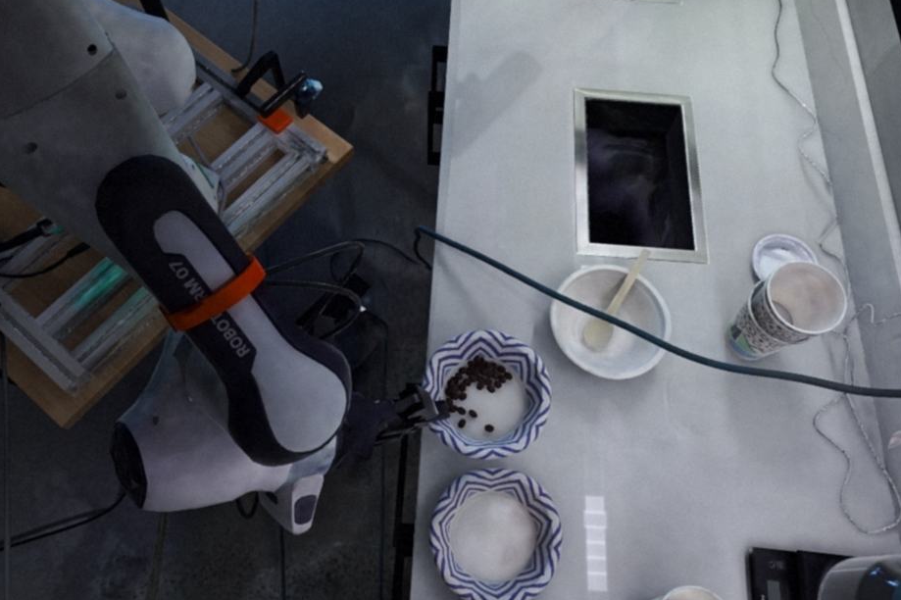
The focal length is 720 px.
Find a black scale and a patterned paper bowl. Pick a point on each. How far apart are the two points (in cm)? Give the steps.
Black scale: pixel (787, 574), depth ≈ 83.3 cm
Patterned paper bowl: pixel (488, 542), depth ≈ 84.6 cm
Gap in the image plane ≈ 34.8 cm
Depth gap = 84.6 − 83.3 = 1.3 cm
Straight-line distance = √(gap in the image plane² + depth gap²) = √(34.8² + 1.3²) = 34.8 cm
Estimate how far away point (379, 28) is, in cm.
227.1
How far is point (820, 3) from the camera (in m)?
1.143
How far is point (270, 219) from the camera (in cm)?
113.2
